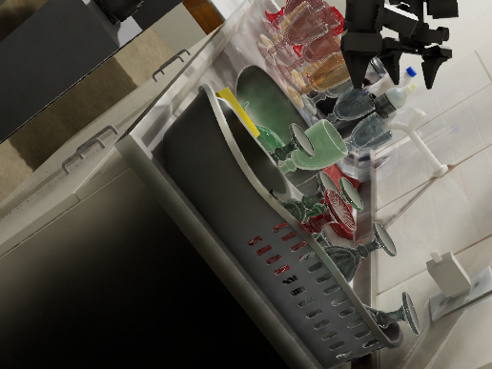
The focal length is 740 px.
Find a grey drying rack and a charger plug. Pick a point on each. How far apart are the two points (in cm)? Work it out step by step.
Grey drying rack: at (194, 153), depth ≈ 110.0 cm
Charger plug: at (453, 282), depth ≈ 118.1 cm
Difference across the image ≈ 46.9 cm
Depth difference = 118.1 - 110.0 = 8.1 cm
Distance = sqrt(difference across the image^2 + depth difference^2) = sqrt(46.9^2 + 8.1^2) = 47.6 cm
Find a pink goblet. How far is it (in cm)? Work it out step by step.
Pixel: (312, 25)
Edges: (264, 58), (319, 17)
Size in pixels = sqrt((319 - 264)^2 + (58 - 17)^2) = 69 px
Real size ≈ 18.4 cm
Distance from the camera = focal length * real size / size in pixels = 740 * 18.4 / 69 = 197.3 cm
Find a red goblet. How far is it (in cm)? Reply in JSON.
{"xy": [333, 198], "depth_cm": 110.7}
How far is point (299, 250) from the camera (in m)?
1.079
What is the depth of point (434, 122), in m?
1.939
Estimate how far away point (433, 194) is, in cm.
158.4
